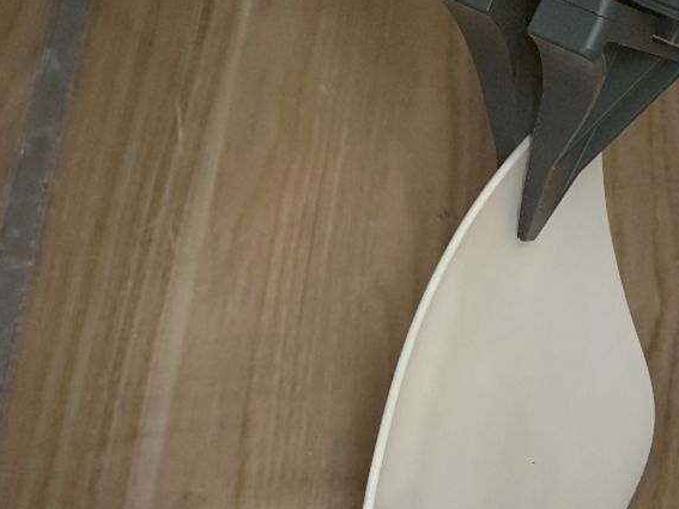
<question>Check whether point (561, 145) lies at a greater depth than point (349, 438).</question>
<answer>no</answer>
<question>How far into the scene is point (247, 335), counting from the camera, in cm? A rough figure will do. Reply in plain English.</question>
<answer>Around 73 cm.</answer>
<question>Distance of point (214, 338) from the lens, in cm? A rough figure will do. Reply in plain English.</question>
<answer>About 73 cm.</answer>
